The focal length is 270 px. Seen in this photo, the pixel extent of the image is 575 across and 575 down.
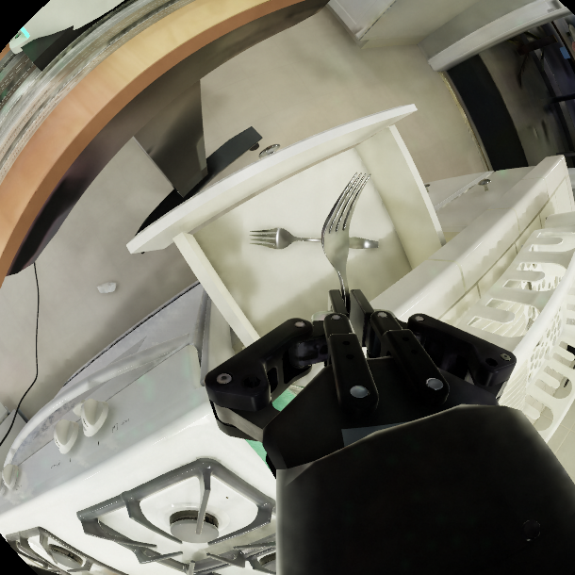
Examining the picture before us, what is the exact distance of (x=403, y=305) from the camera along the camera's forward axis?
24.0 cm

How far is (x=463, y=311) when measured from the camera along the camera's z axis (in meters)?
0.262

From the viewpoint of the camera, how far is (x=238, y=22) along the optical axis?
0.190 metres

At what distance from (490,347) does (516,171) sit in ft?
2.037

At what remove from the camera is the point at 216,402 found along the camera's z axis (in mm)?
86

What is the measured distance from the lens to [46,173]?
167 millimetres

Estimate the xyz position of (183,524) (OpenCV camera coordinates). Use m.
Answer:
(-0.138, 0.296, 0.225)

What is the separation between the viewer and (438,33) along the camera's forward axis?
2.938 feet

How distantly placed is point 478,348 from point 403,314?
14.8cm

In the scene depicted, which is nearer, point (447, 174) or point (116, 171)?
point (116, 171)

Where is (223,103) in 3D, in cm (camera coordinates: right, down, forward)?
(-28.9, -80.2, 95.4)

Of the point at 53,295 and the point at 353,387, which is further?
the point at 53,295

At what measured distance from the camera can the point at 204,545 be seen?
10.97 inches

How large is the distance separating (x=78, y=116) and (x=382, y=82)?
4.953 feet

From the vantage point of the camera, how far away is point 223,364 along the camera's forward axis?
95 millimetres

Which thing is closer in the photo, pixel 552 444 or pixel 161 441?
pixel 161 441

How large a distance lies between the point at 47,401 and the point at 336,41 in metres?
2.476
